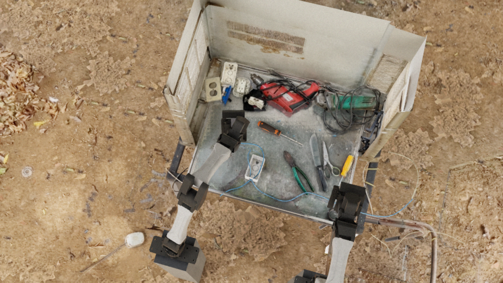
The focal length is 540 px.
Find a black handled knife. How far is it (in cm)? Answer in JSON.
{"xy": [312, 140], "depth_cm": 242.2}
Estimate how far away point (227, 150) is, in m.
2.043
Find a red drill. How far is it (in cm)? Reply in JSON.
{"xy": [289, 102], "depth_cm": 242.7}
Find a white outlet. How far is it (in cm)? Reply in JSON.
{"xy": [242, 82], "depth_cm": 248.7}
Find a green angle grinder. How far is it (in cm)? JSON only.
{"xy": [354, 102], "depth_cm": 239.6}
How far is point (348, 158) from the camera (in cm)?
238.3
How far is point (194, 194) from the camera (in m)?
1.977
